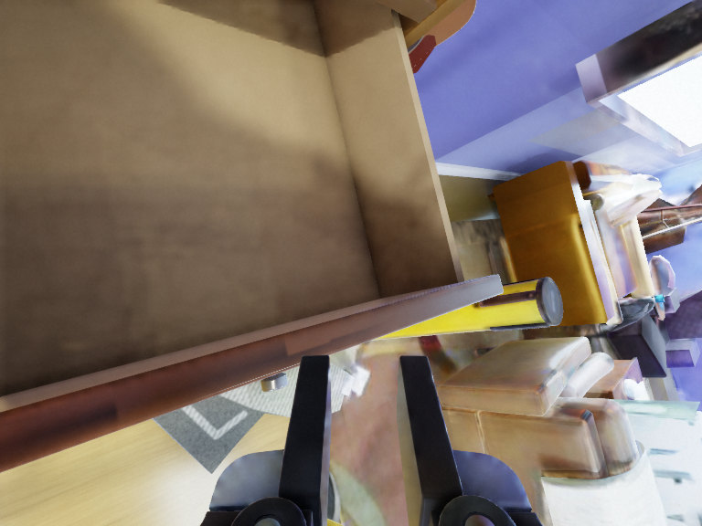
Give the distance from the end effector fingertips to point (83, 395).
I estimate 8.5 cm.
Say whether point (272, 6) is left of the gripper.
yes
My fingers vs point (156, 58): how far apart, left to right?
It's 13.9 cm left.
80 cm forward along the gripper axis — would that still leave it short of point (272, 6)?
no
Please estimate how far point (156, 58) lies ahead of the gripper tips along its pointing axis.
It's 22.6 cm.
